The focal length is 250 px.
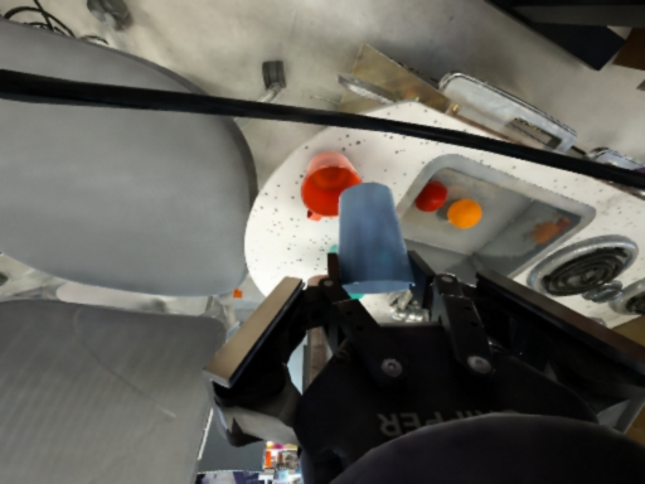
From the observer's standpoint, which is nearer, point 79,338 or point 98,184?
point 98,184

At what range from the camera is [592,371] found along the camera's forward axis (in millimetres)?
76

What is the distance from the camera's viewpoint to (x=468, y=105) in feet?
1.10

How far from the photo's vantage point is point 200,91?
1.023ft

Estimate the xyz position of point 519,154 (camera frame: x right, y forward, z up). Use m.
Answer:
(0.044, 0.055, 0.019)

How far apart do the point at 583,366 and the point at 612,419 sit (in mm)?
16

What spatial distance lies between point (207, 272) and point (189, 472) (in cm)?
31.2

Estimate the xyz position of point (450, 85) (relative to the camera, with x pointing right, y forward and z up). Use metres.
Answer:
(0.165, 0.320, 0.203)

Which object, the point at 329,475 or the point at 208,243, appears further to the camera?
the point at 208,243

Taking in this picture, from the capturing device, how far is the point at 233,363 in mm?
74

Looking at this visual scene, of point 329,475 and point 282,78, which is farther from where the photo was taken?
point 282,78

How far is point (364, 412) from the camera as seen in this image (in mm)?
65

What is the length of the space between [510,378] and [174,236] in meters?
0.48

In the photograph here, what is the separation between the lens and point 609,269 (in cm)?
35.7

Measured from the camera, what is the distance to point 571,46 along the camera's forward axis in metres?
0.60

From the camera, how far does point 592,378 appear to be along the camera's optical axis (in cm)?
7.4

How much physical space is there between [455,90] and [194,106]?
1.266 feet
